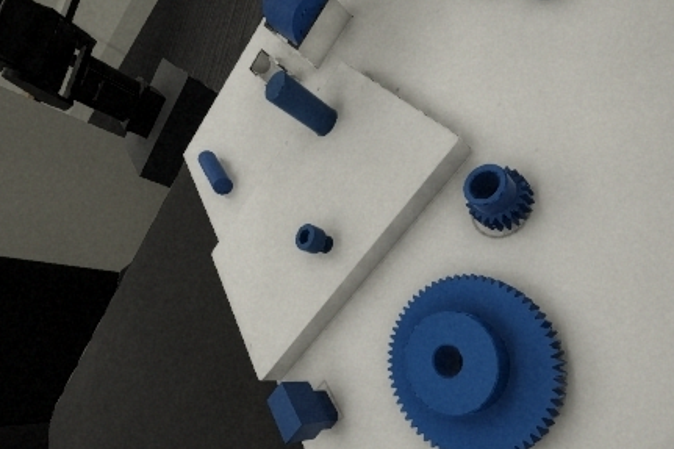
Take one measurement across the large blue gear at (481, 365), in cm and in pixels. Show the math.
Actual size ≈ 6.0 cm
Opposite edges: (397, 399), (553, 337)
Size in the image = sqrt((553 - 397)^2 + (399 - 337)^2) = 168 px
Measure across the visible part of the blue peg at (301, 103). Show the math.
Actual size ≈ 3.9 cm
Opposite edges: (269, 81), (334, 126)
Size in the image = sqrt((334 - 269)^2 + (126 - 81)^2) = 79 px
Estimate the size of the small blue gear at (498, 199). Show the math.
Actual size ≈ 2.2 cm
Opposite edges: (493, 164), (503, 226)
Size in the image = sqrt((503 - 493)^2 + (226 - 164)^2) = 63 px
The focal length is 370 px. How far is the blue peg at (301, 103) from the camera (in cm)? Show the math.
Distance from the camera = focal length * actual size / size in the image = 370 * 3.9 / 79 = 18.3 cm
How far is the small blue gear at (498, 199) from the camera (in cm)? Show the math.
Distance from the camera = focal length * actual size / size in the image = 370 * 2.2 / 63 = 12.9 cm
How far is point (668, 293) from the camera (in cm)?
10.5
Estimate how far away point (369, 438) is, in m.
0.15
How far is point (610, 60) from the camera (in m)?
0.13
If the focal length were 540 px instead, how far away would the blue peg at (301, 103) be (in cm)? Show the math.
Distance from the camera = focal length * actual size / size in the image = 540 * 3.9 / 79 = 26.7 cm
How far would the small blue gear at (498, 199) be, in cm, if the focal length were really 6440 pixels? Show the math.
Distance from the camera = focal length * actual size / size in the image = 6440 * 2.2 / 63 = 224.9 cm
